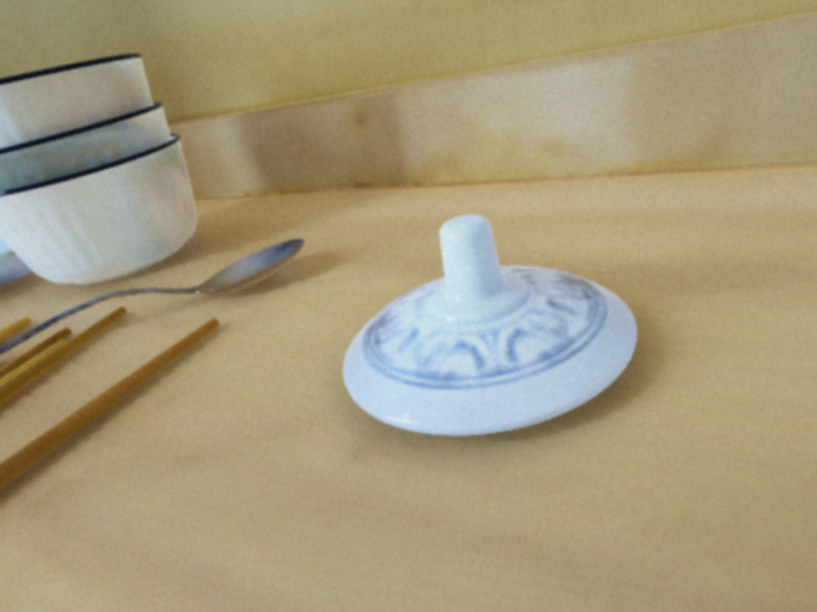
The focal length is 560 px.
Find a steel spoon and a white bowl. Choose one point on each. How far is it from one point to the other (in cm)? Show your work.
Steel spoon: at (232, 276), depth: about 27.6 cm
White bowl: at (144, 190), depth: about 30.0 cm
Offset in the image plane: about 7.6 cm
Depth offset = 30.0 - 27.6 = 2.4 cm
Straight-line distance = sqrt(offset in the image plane^2 + depth offset^2) = sqrt(7.6^2 + 2.4^2) = 8.0 cm
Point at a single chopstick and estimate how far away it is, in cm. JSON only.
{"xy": [24, 455], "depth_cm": 16.9}
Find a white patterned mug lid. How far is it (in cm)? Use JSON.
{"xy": [432, 358], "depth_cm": 14.6}
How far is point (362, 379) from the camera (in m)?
0.156
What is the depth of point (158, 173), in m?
0.305
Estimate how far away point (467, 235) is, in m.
0.146
